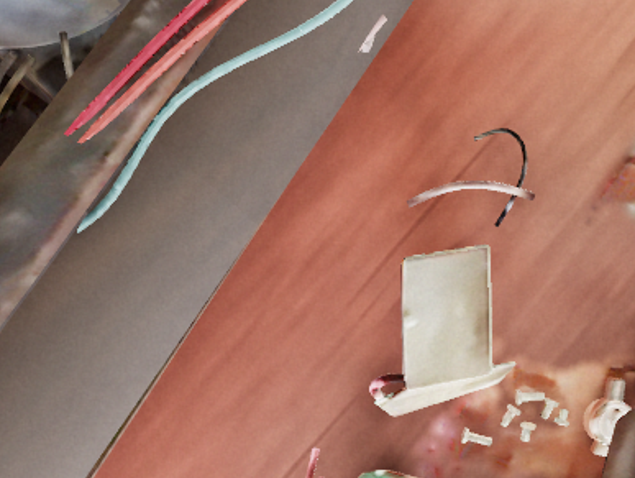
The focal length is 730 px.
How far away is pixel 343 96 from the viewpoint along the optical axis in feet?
0.799

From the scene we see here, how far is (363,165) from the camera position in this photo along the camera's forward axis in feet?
0.908

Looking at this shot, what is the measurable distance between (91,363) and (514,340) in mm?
158

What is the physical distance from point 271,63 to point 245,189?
51 mm

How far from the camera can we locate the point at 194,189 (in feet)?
0.528

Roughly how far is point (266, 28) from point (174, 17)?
0.026 m

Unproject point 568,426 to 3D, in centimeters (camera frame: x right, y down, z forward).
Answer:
(9.5, 7.0, 26.2)

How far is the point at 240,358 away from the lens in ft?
0.895

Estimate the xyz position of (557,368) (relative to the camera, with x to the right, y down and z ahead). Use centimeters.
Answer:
(9.0, 4.8, 26.5)

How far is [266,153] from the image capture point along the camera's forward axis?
0.649 feet

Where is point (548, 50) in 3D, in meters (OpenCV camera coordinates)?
(0.087, -0.070, 0.276)

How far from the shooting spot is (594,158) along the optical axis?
0.891 feet

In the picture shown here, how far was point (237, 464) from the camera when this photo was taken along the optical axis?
0.882ft

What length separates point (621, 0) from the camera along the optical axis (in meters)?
0.277

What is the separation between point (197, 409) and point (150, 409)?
17 millimetres

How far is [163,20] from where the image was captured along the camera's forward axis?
0.119 m
